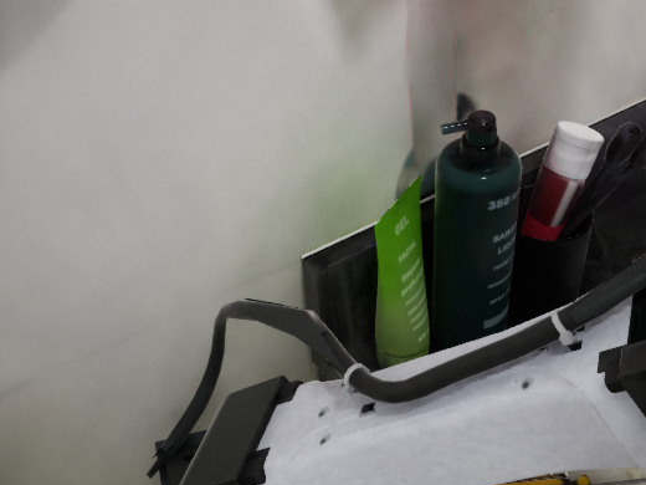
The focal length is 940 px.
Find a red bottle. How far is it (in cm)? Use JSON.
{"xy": [542, 213], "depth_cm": 69.0}
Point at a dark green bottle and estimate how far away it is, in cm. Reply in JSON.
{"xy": [480, 289], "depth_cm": 65.8}
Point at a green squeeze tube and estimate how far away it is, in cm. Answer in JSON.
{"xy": [396, 335], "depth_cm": 66.2}
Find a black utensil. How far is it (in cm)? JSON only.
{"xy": [641, 158], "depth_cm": 63.2}
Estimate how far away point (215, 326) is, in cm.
55.7
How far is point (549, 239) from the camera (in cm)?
69.6
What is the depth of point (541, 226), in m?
0.694
